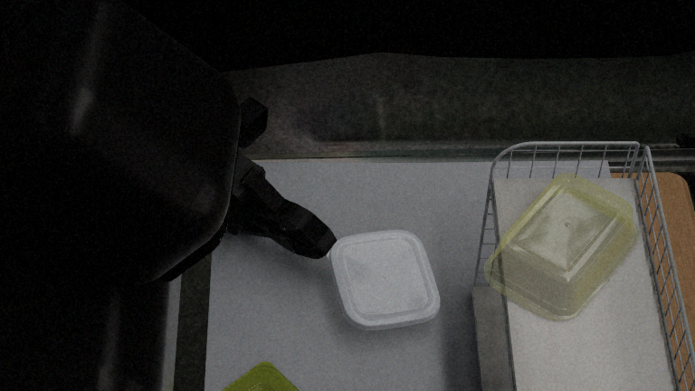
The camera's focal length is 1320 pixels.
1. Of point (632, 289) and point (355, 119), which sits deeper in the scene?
Of point (632, 289) and point (355, 119), the camera is farther from point (355, 119).
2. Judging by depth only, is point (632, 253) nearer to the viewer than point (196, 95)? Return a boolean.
False
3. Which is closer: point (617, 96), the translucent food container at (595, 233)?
Checking point (617, 96) against the translucent food container at (595, 233), the one with less depth is the translucent food container at (595, 233).
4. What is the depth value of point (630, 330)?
Point (630, 330) has a depth from the camera of 4.2 ft.
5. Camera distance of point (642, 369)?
In camera coordinates, point (642, 369) has a depth of 4.1 ft.
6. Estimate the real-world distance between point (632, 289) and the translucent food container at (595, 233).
Point (632, 289) and the translucent food container at (595, 233) are 0.2 ft apart.
